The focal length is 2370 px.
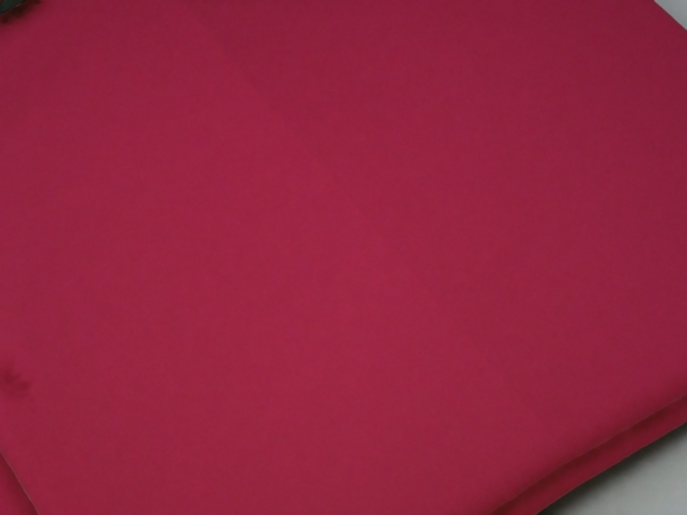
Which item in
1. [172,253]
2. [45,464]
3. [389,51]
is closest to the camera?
[45,464]

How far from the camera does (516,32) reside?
0.637m

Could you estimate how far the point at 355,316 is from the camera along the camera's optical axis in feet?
1.872

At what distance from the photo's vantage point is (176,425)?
21.81 inches

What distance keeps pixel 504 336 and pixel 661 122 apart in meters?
0.086

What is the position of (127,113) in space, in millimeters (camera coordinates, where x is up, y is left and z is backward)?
(37, 56, -618)

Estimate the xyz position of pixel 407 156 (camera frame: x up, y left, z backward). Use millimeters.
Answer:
(26, -16, -605)

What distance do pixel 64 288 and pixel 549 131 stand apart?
0.132 m

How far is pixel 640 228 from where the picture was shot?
1.935 feet

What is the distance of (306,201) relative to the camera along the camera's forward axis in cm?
59.4

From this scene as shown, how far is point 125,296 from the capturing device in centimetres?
57.9

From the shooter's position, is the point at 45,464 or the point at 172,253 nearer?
the point at 45,464

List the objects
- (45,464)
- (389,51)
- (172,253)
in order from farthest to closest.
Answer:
1. (389,51)
2. (172,253)
3. (45,464)

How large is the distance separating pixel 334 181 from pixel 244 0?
0.235ft

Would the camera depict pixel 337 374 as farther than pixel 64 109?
No

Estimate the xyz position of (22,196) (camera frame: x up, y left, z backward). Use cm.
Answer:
(1.6, 8.2, -60.3)

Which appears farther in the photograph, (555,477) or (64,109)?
(64,109)

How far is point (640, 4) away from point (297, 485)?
18.5cm

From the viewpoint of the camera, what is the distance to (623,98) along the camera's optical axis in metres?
0.621

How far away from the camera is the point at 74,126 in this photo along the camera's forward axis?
0.616 m

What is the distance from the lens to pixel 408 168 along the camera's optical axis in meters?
0.602

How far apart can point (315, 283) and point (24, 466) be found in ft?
0.276
